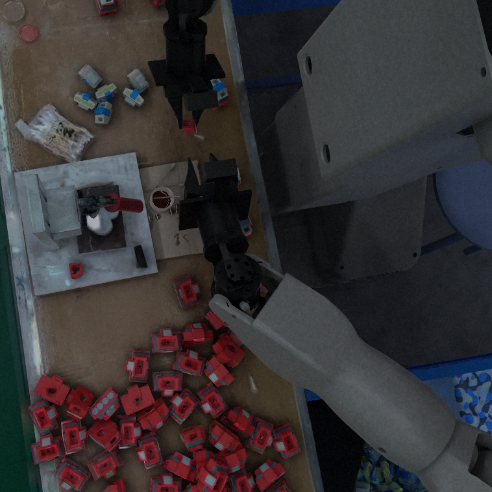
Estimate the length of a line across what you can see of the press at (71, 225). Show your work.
Physical size ≈ 19.8 cm
Opposite edges: (24, 234), (146, 212)
Apparent size = √((146 - 24)² + (234 - 212)²) = 124 px
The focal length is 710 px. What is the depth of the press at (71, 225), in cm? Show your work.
Depth = focal length × physical size / apparent size = 710 × 19.8 / 124 = 113.4 cm
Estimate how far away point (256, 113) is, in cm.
176.1
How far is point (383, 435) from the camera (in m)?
0.863
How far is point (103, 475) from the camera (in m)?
1.066
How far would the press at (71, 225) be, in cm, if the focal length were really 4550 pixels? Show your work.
Depth = focal length × physical size / apparent size = 4550 × 19.8 / 124 = 726.5 cm
